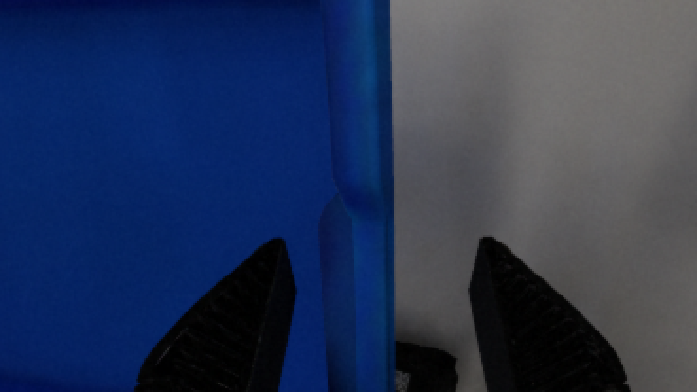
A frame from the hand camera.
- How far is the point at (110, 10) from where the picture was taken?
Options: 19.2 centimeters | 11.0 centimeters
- 19.2 centimeters
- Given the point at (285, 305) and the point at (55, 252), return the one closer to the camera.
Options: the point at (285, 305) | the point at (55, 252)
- the point at (285, 305)
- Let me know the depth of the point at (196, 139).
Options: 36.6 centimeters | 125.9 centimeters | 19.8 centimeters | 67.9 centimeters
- 19.8 centimeters
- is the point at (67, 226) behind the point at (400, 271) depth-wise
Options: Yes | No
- No
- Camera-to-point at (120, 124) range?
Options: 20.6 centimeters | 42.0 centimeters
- 20.6 centimeters
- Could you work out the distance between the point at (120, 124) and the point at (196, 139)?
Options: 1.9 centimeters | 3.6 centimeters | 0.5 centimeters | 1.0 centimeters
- 3.6 centimeters
